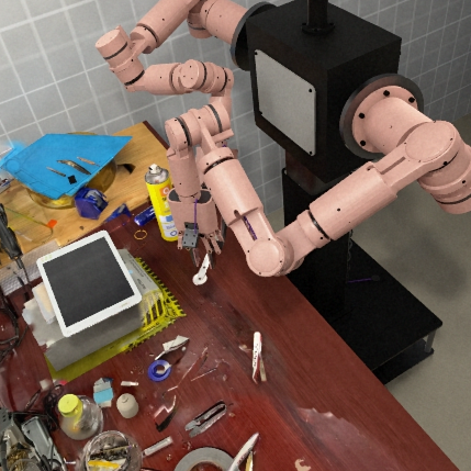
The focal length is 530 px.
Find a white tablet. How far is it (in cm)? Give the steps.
Location: (97, 277)
Edge pixels: (49, 299), (124, 265)
Size in pixels = √((124 - 49)² + (299 - 265)²) = 82 px
Real size ≈ 17.5 cm
Distance from the camera = focal length · real size / size in pixels = 530 · 17.5 / 82 = 113.1 cm
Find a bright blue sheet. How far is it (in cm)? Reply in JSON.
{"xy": [45, 179], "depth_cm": 157.4}
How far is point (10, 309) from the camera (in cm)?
136.2
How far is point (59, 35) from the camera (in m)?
1.57
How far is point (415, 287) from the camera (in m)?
2.15
